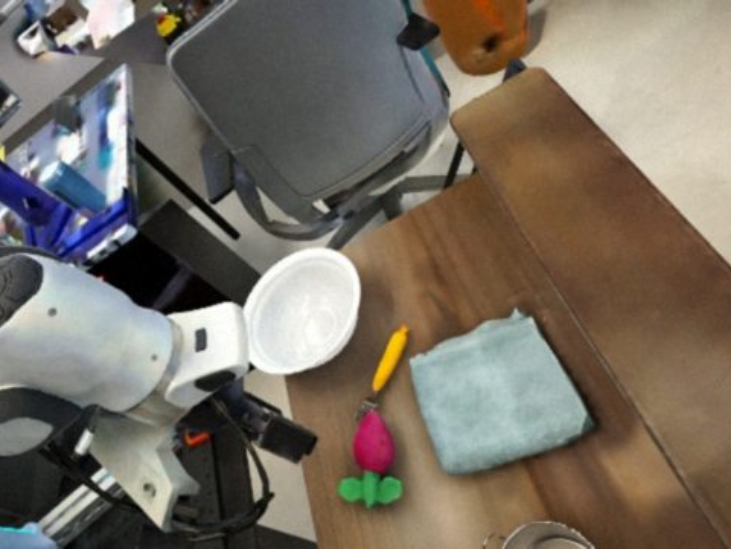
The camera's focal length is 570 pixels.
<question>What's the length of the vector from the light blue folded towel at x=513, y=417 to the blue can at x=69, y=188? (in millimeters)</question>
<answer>1034 mm.</answer>
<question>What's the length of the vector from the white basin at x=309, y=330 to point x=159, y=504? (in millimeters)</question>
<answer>474 mm.</answer>
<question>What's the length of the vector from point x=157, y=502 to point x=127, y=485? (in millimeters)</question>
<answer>46 mm.</answer>
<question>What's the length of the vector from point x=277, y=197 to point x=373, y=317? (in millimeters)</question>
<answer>627 mm.</answer>
